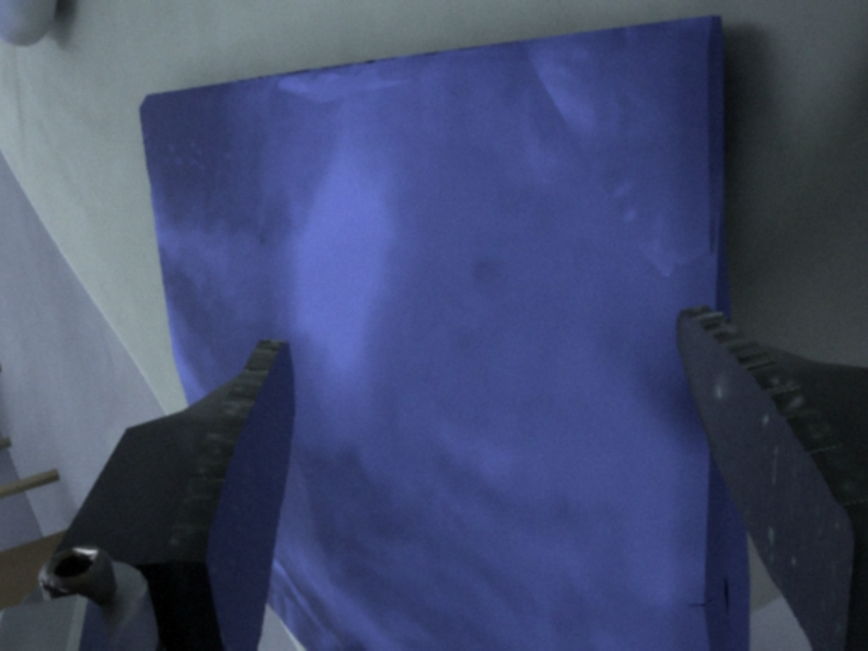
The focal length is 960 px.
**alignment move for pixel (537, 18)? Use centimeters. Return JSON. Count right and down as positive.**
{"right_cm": 1.7, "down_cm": -4.1}

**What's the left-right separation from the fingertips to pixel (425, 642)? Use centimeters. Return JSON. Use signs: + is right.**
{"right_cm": -0.4}

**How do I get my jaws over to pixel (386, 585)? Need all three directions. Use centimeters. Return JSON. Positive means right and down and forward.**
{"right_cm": -1.5, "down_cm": 11.5, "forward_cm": 9.9}

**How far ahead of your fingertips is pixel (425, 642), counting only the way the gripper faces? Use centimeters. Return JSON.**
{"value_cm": 8.8}

